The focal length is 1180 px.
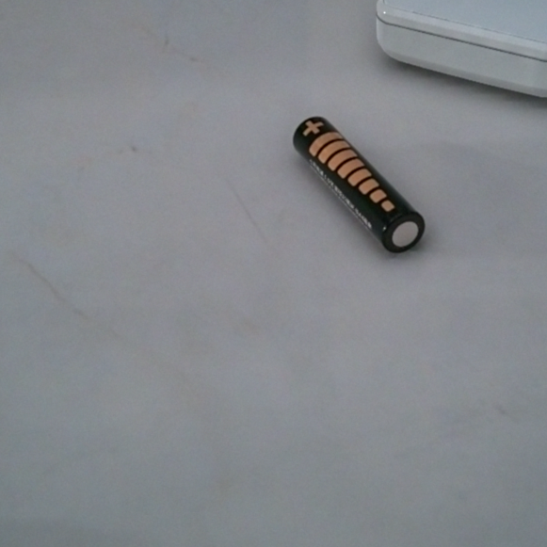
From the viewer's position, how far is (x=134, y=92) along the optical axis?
0.30 meters

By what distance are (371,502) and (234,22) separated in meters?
0.17

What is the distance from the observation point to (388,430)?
0.21 metres

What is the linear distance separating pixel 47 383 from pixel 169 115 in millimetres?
94

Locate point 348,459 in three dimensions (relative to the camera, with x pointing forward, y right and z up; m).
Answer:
(0.203, 0.013, -0.032)

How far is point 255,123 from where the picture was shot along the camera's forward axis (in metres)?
0.29

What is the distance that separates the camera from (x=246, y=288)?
24.0 cm

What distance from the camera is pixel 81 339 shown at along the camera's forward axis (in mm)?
233

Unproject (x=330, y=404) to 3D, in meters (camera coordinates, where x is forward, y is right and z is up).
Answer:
(0.213, 0.010, -0.024)

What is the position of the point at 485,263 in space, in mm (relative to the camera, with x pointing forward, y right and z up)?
(240, 43, 2)

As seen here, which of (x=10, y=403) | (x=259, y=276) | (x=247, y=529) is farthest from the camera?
(x=259, y=276)

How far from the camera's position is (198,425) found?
212 millimetres

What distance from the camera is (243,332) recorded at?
0.755 feet

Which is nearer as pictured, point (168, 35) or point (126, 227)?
point (126, 227)

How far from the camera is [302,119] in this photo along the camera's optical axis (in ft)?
0.94

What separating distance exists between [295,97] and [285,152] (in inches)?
0.97

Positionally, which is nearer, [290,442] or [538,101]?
[290,442]

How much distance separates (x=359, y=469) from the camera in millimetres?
201

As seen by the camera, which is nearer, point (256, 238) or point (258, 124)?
point (256, 238)

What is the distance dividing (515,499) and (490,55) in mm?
124

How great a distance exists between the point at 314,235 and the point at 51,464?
77mm

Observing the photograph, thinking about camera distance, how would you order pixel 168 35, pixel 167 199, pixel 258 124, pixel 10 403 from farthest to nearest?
pixel 168 35, pixel 258 124, pixel 167 199, pixel 10 403
